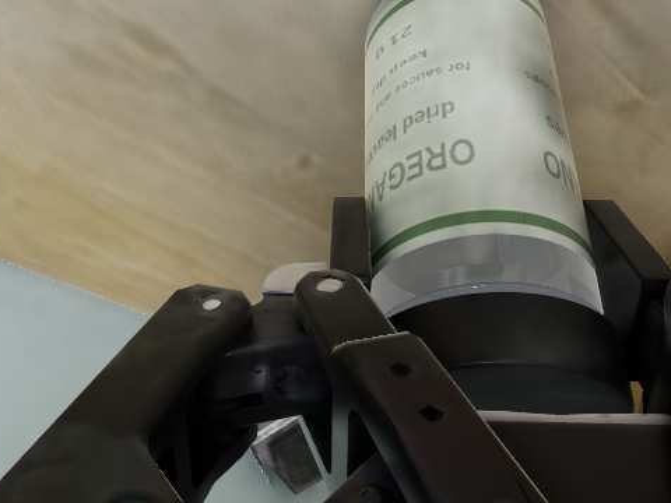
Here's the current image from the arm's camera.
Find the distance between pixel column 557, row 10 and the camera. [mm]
205
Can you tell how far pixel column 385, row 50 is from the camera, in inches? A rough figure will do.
7
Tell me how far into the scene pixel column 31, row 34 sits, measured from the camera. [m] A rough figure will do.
0.21
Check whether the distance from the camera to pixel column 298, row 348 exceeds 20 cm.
No
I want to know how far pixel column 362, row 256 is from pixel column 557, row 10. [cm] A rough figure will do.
10
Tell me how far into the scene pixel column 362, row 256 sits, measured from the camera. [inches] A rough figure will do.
6
